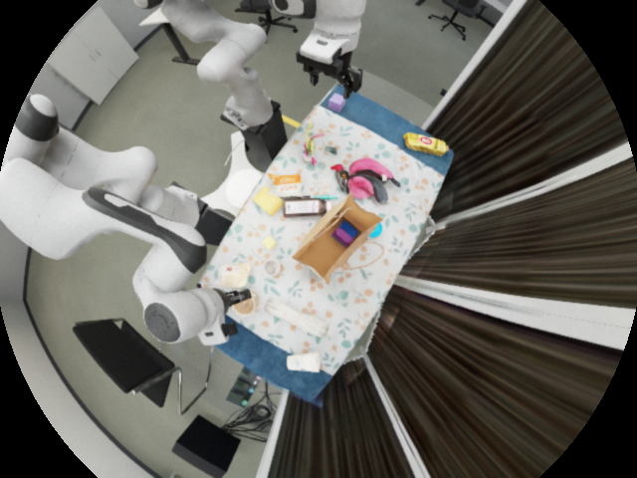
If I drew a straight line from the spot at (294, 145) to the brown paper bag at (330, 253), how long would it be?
42.5 centimeters.

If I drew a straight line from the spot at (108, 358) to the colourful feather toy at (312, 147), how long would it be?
127.7 centimeters.

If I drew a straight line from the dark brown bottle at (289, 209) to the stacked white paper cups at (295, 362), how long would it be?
51.1 centimeters.

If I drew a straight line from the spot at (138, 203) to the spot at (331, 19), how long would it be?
63.6 centimeters.

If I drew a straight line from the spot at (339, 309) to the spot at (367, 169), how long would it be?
48.3 centimeters.

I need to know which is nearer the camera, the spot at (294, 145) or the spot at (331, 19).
The spot at (331, 19).

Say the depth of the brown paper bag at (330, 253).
75.4 centimeters.

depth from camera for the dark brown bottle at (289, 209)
73.1 centimeters.

